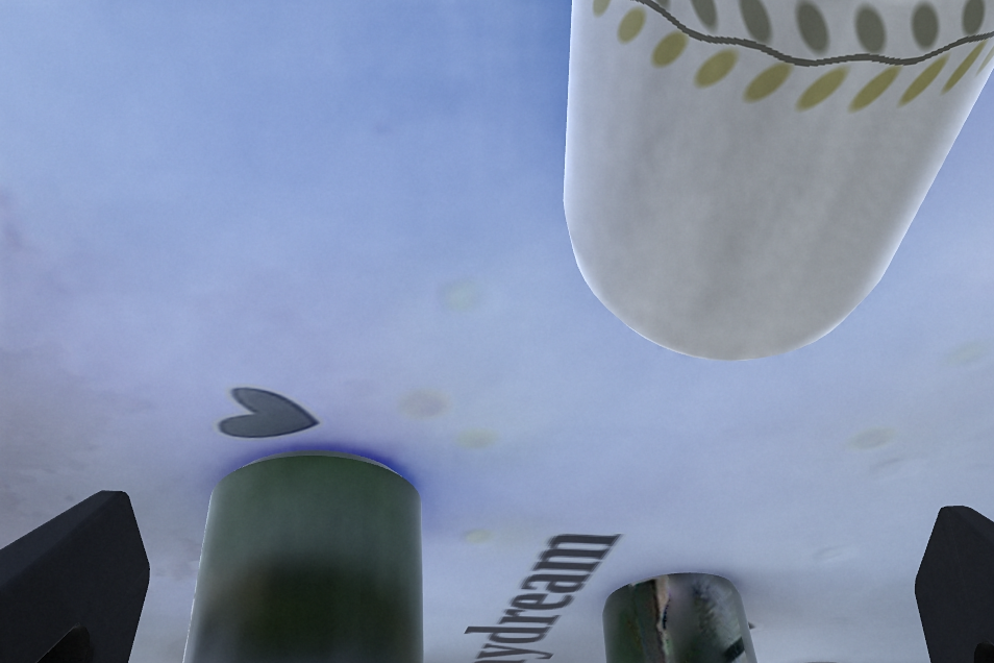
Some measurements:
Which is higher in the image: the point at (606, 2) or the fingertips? The point at (606, 2) is higher in the image.
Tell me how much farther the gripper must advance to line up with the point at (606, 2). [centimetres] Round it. 5 cm forward.
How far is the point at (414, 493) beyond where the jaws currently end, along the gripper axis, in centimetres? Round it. Close to 15 cm.
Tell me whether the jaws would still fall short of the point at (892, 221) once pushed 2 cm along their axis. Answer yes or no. yes
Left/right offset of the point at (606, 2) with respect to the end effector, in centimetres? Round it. 1 cm right, roughly.
